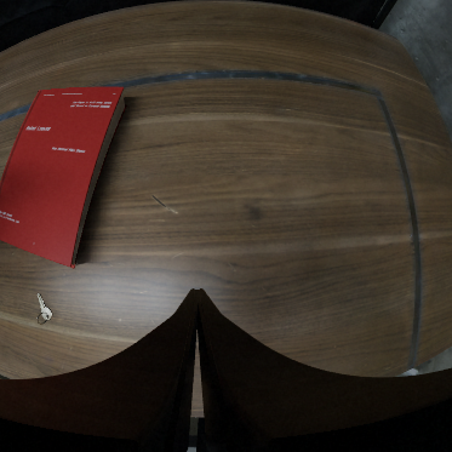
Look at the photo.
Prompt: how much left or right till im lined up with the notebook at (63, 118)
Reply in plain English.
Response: Seen from the wrist camera, the notebook is offset from the fingertips by 7.0 inches left.

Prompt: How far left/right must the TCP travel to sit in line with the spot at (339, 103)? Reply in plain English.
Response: The side-to-side move that centers the gripper on the spot at (339, 103) is 8.9 inches right.

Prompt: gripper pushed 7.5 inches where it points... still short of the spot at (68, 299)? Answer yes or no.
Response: No

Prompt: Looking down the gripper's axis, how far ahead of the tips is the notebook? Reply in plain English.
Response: Projected onto the approach axis, the distance from the fingertips to the notebook comes to 9.1 inches.

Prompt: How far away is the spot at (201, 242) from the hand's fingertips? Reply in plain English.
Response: The distance from the fingertips to the spot at (201, 242) is 6.4 inches.

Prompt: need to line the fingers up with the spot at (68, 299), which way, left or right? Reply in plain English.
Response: Compared with the jaws, the spot at (68, 299) is off to the left.

